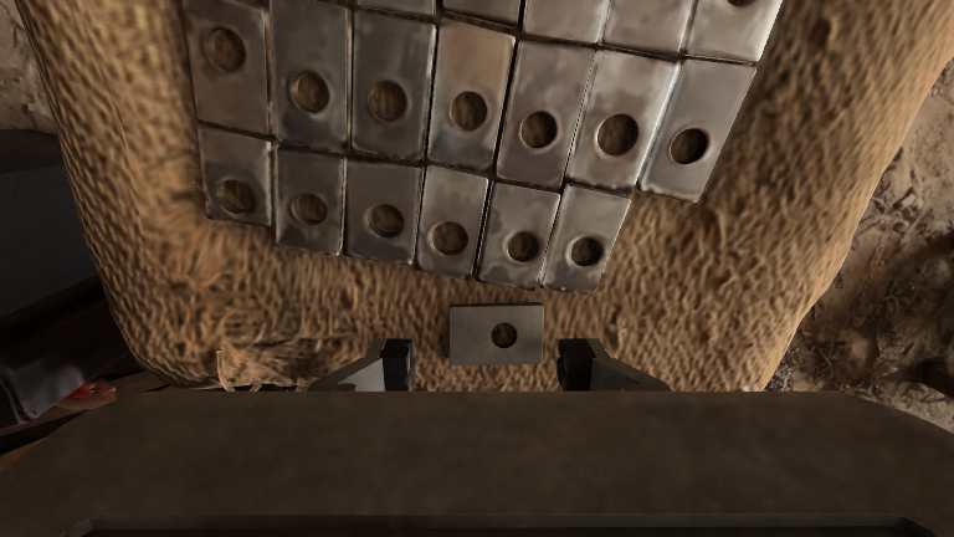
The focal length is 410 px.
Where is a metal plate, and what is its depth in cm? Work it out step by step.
Pixel: (478, 321)
Edges: (448, 333), (542, 333)
Size in the image = 542 - 448 = 94 px
Actual size ≈ 3.8 cm
Depth = focal length * actual size / size in the image = 410 * 3.8 / 94 = 16.6 cm
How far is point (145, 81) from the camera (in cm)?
12.5
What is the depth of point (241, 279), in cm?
15.5
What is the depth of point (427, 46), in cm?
12.4
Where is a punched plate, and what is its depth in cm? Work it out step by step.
Pixel: (477, 52)
Edges: (433, 89), (502, 102)
Size in the image = sqrt((502 - 433)^2 + (102 - 89)^2) = 70 px
Actual size ≈ 2.2 cm
Depth = focal length * actual size / size in the image = 410 * 2.2 / 70 = 12.9 cm
